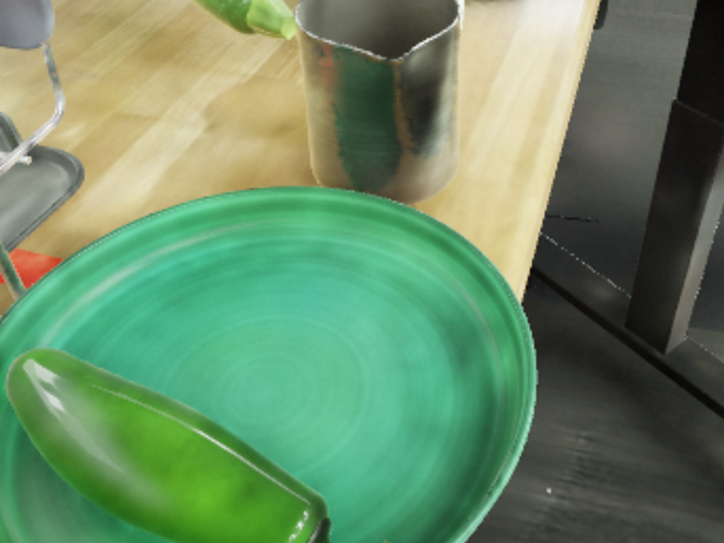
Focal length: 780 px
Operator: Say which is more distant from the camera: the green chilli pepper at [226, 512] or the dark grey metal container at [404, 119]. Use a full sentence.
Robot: Between the green chilli pepper at [226, 512] and the dark grey metal container at [404, 119], the object deeper in the scene is the dark grey metal container.
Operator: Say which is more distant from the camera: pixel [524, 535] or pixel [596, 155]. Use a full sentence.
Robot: Between pixel [524, 535] and pixel [596, 155], the object deeper in the scene is pixel [596, 155].
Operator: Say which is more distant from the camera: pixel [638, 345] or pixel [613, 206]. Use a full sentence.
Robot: Between pixel [638, 345] and pixel [613, 206], the object deeper in the scene is pixel [613, 206].
